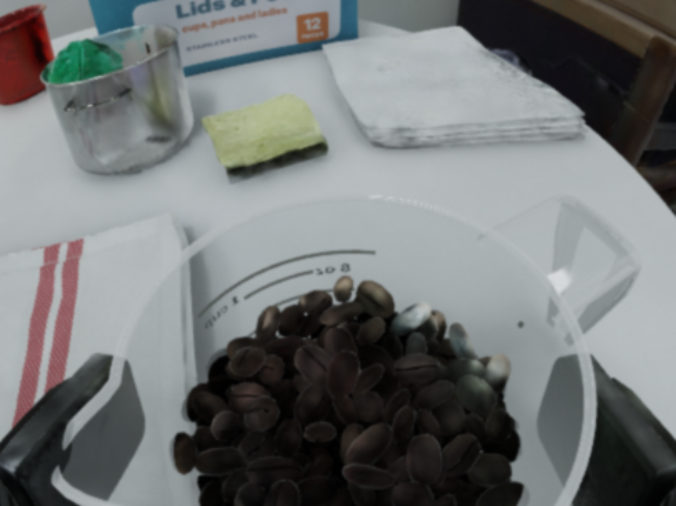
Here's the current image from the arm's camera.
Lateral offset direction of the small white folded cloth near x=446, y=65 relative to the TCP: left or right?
Right

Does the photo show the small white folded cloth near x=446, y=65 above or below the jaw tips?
Above

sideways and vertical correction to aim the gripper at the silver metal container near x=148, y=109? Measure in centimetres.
11.5 cm left; 5.7 cm up

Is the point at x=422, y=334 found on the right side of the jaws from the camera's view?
Yes

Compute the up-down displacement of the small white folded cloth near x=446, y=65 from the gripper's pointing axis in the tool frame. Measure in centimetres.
8.8 cm up

